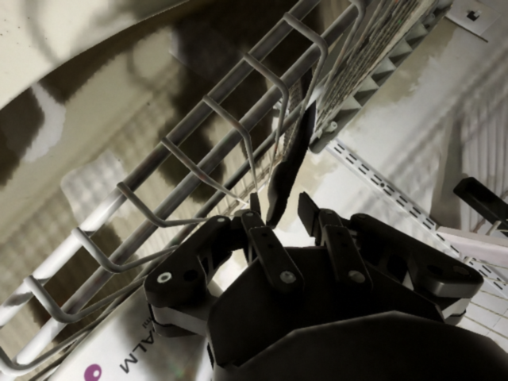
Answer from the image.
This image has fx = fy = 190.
Please estimate how far point (144,105) lies ahead of the gripper tips along its pointing axis. I need it in meters. Format: JSON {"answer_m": 0.329}
how much do we shift the wrist sideways to center the fingers on point (144,105)
I need it in meters. Format: JSON Positive means left. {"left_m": 0.259}
Moving forward 0.4 m along where it's aimed, does the hand stay short of point (436,170)? Format: JSON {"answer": false}
In the camera's picture, would you move the gripper up or down to point at point (144,105)? Format: JSON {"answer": "up"}
Give the distance from the end effector fingertips to point (259,194). I need it in meters. Format: JSON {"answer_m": 0.230}
How far left/right must the TCP travel to sit in line with point (436,170)? I need it in meters. Format: JSON Count left as positive. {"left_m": -0.361}
